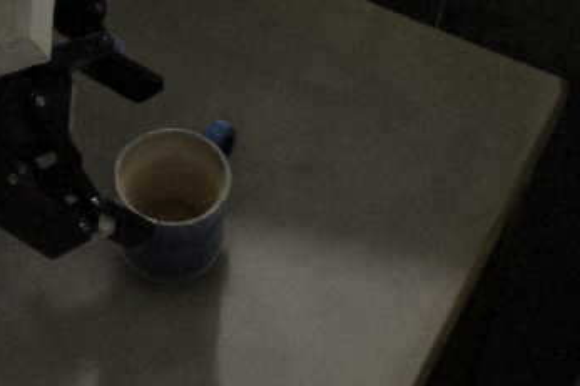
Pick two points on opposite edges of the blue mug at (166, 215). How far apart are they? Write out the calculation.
Real size ~ 8.5 cm
Edges: (158, 282), (178, 128)
Apparent size = sqrt((178 - 158)**2 + (282 - 128)**2) = 155 px
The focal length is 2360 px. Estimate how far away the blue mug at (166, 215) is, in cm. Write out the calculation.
Depth = focal length * real size / apparent size = 2360 * 8.5 / 155 = 129.4 cm
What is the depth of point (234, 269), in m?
1.295
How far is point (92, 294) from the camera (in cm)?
128.5
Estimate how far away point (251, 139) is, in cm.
134.1
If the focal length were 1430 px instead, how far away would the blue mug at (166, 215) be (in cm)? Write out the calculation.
Depth = focal length * real size / apparent size = 1430 * 8.5 / 155 = 78.4 cm
